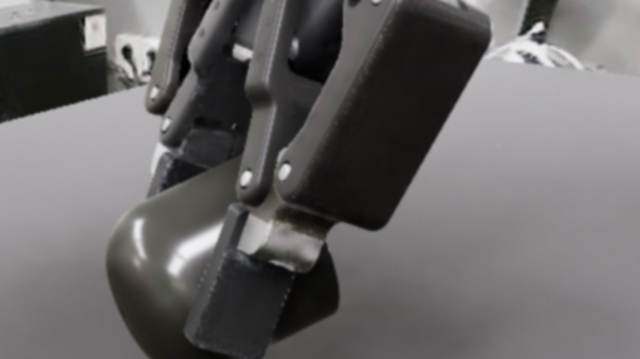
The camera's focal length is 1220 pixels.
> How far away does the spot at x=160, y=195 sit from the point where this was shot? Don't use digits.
Thirty-three centimetres.
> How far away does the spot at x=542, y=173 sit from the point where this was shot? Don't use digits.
Sixty-six centimetres.
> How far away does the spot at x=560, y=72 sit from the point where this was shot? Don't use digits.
Ninety-three centimetres.
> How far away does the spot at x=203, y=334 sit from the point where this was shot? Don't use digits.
Thirty-one centimetres.
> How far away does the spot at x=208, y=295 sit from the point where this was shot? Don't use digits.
Thirty-one centimetres.
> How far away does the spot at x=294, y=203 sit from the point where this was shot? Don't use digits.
Twenty-eight centimetres.
